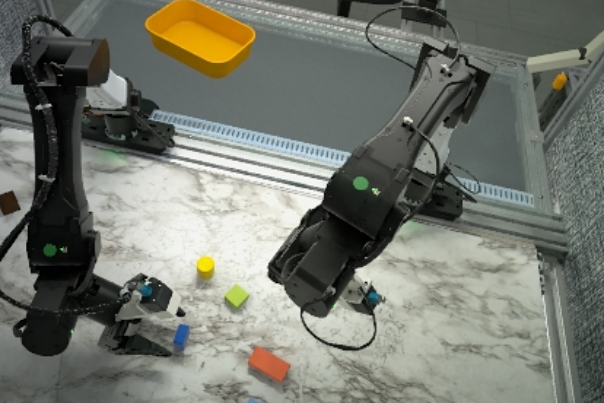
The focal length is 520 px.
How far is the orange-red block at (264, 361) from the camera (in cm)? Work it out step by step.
True size ≈ 6.0 cm
Edges: (251, 354), (285, 374)
Size in the image = √((285 - 251)² + (374 - 354)²) = 39 px
Distance from the camera = focal length × true size / size in the image = 520 × 6.0 / 39 = 80.0 cm
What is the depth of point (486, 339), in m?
0.879
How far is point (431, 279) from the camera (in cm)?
94.1
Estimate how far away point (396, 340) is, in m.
0.860
